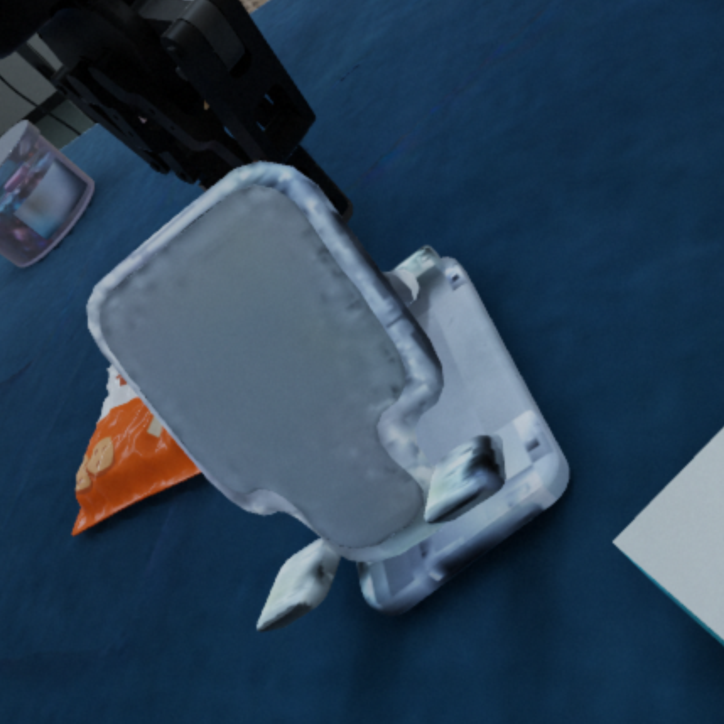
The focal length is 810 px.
Q1. What is the Euclidean distance between point (196,360) and point (507,399)?
[A] 9 centimetres
[B] 4 centimetres
A1. [A] 9 centimetres

Q2. camera to point (186,449) distance pls
[A] 38 centimetres
[B] 19 centimetres
A2. [B] 19 centimetres

Q3. Estimate, in the real 3D scene, the distance from point (193,71) to point (152,340).
[A] 10 centimetres
[B] 6 centimetres
[C] 16 centimetres
A3. [A] 10 centimetres

Q4. Nearer to camera: point (196,360), or point (193,71)?
[A] point (193,71)
[B] point (196,360)
A4. [B] point (196,360)

Q5. Given point (243,61) and point (152,340), return the one closer to the camera.
[A] point (243,61)
[B] point (152,340)
A5. [B] point (152,340)

